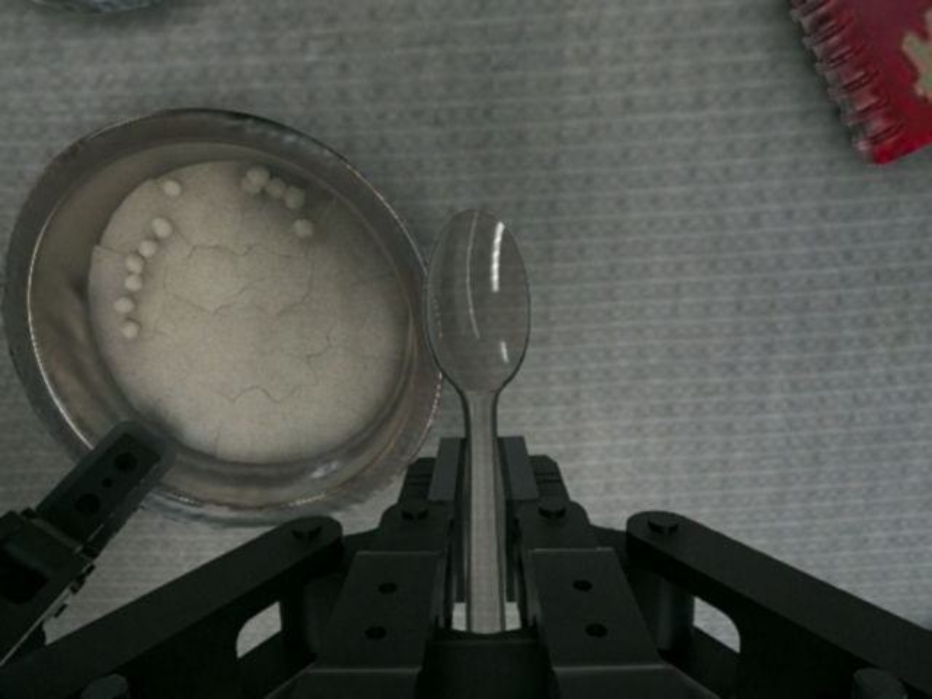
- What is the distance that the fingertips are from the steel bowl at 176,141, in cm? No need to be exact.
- Something like 13 centimeters.
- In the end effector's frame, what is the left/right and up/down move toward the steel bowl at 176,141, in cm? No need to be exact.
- It's 9 centimeters to the left and 8 centimeters up in the gripper's frame.
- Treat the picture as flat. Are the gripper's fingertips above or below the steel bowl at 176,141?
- In the picture, the gripper's fingertips are below the steel bowl at 176,141.
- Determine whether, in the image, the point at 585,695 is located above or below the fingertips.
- The point at 585,695 appears below the fingertips in the image.
